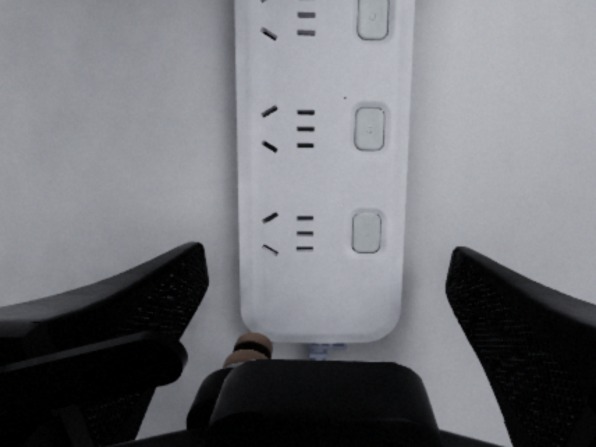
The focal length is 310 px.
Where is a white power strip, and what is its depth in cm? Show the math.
Pixel: (314, 191)
Endpoints: (237, 118), (409, 118)
Size in pixels = 409 − 237 = 172 px
True size ≈ 6.9 cm
Distance from the camera = focal length × true size ÷ size in pixels = 310 × 6.9 ÷ 172 = 12.4 cm
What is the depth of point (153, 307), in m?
0.090
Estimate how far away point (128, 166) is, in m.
0.150
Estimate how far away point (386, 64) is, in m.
0.119
